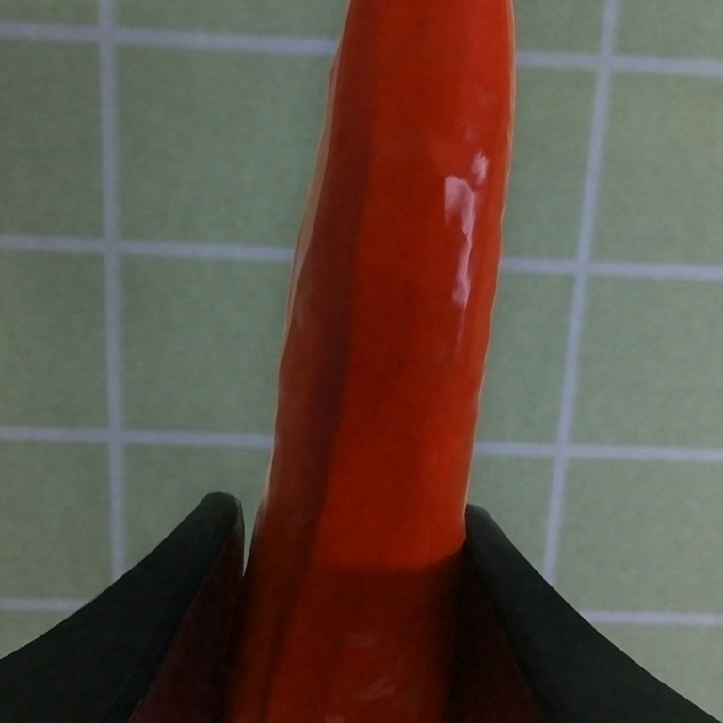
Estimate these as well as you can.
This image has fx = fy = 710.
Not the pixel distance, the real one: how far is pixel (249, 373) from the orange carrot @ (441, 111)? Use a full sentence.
The straight-line distance between pixel (249, 373) and the orange carrot @ (441, 111) is 82 mm.
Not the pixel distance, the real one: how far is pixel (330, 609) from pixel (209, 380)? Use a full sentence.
The straight-line distance between pixel (330, 609) and pixel (209, 380) is 70 mm.
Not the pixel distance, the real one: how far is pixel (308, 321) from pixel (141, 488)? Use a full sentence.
The straight-line distance between pixel (308, 321) and pixel (141, 488) is 82 mm.
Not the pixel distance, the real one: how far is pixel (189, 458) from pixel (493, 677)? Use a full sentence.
The straight-line distance between pixel (189, 458) and pixel (493, 677) is 88 mm.
